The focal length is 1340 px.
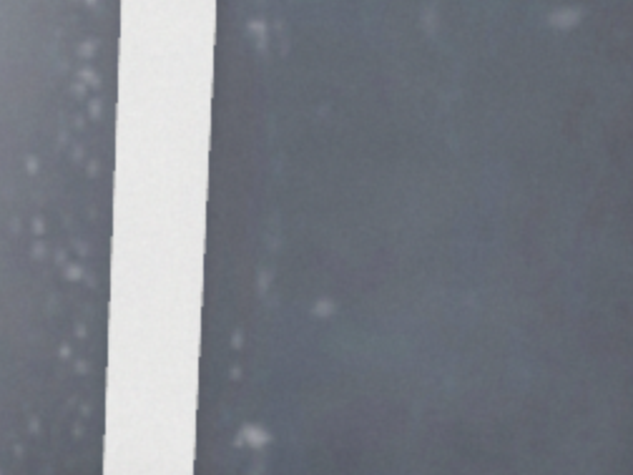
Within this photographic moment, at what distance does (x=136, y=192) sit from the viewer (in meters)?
0.125

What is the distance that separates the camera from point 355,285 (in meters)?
0.129

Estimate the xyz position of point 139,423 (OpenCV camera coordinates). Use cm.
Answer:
(-1.7, 1.8, 12.9)

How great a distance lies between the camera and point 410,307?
130 mm

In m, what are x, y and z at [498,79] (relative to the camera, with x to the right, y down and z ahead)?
(0.017, -0.015, 0.127)

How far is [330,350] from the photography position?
13.0 centimetres

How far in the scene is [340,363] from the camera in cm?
13.1

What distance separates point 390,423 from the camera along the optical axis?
132 mm

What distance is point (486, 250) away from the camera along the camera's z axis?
0.130m

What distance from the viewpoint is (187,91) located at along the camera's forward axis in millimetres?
124

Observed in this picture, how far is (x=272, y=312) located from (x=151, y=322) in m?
0.012

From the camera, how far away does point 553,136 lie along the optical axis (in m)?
0.129

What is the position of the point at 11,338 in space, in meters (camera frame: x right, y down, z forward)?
(-0.029, 0.010, 0.126)
